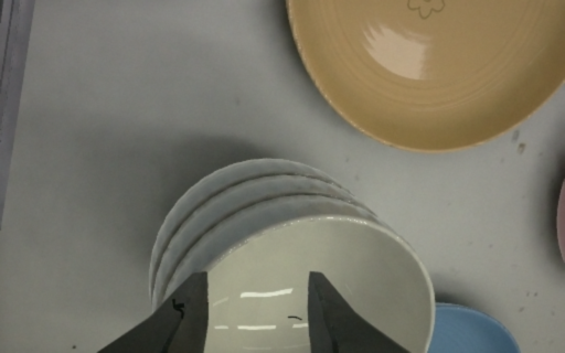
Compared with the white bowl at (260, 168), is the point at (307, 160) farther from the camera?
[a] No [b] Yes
[b]
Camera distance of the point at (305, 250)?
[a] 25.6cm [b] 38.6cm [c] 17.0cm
[a]
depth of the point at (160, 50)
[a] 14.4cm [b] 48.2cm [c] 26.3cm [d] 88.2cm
[c]
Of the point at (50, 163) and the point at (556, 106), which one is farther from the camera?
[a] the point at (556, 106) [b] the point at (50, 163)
[a]
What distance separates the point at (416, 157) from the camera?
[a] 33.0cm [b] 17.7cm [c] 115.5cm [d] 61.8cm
[a]
